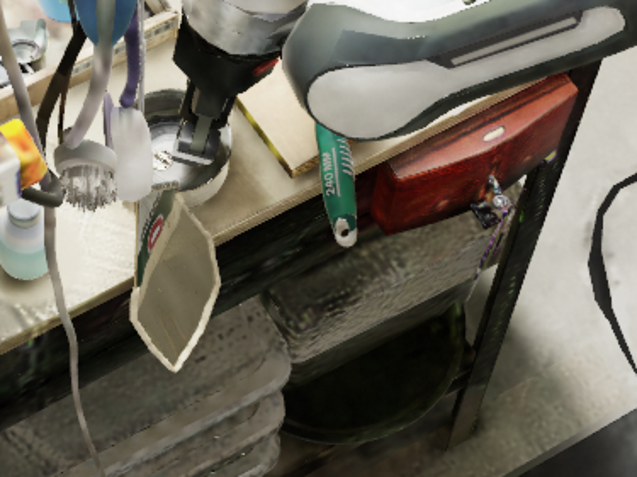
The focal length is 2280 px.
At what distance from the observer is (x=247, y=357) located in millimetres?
2061

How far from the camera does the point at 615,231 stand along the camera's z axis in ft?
8.967

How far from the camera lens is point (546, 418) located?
262.1cm

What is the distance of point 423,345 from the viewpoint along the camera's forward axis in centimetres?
237.5

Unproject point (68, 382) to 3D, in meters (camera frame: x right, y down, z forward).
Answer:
(-0.199, 0.115, 1.822)

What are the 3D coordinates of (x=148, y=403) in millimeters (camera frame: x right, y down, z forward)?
(-151, 147, 2035)

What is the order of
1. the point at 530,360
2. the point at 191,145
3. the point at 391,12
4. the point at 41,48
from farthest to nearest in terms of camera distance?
the point at 530,360, the point at 41,48, the point at 191,145, the point at 391,12

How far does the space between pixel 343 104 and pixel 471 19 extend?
101 millimetres

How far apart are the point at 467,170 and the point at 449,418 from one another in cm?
87.4

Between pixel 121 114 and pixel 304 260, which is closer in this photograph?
pixel 121 114

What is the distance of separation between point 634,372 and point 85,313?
1.079 m

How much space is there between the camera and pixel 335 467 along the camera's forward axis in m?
2.581

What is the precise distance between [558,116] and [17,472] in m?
0.577

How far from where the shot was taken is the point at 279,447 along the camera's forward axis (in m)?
2.244

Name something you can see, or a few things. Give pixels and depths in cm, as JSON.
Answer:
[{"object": "hanging pentagonal packaging", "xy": [172, 265], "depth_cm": 163.9}]

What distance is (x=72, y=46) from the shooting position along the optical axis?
1.365m

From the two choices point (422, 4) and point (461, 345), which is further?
point (461, 345)

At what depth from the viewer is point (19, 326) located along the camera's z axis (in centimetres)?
163.6
